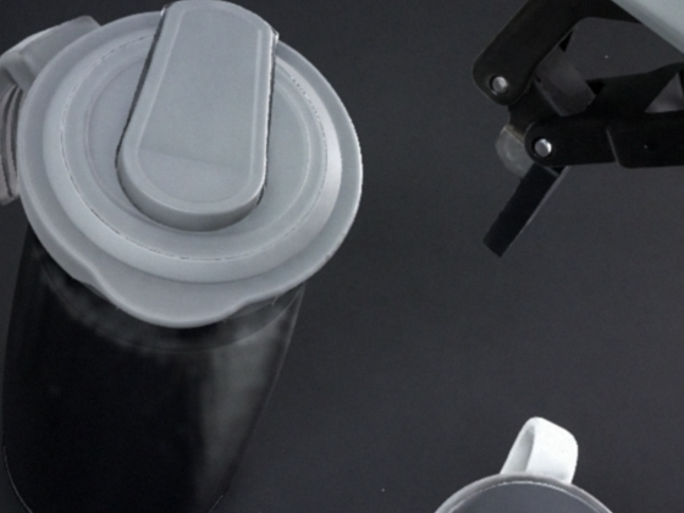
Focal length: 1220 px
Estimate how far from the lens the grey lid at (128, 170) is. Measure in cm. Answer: It's roughly 29cm from the lens.
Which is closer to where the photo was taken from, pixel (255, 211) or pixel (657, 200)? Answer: pixel (255, 211)
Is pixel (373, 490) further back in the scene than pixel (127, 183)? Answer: yes
